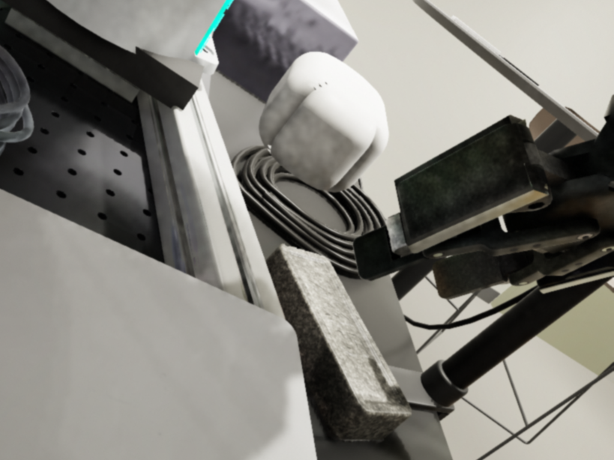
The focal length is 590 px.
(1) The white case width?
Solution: ~114 millimetres
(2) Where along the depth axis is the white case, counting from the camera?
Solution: ~485 millimetres
